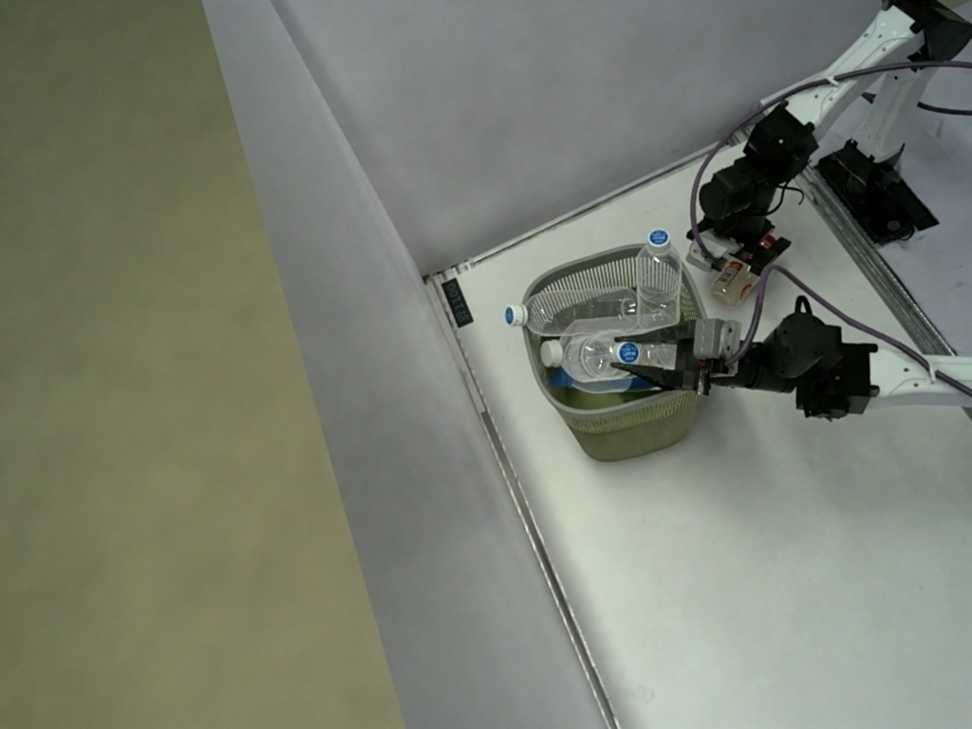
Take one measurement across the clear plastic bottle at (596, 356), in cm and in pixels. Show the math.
Actual span ≈ 6.5 cm
Edges: (595, 334), (598, 380)
Span in the image = sqrt((598 - 595)^2 + (380 - 334)^2) = 46 px
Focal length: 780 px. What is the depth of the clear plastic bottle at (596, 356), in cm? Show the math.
Distance from the camera = focal length * actual span / span in the image = 780 * 6.5 / 46 = 110.2 cm
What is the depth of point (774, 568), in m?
1.221
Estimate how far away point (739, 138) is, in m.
1.562
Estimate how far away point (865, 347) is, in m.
0.901
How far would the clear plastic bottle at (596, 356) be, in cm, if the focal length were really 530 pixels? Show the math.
Distance from the camera = focal length * actual span / span in the image = 530 * 6.5 / 46 = 74.9 cm
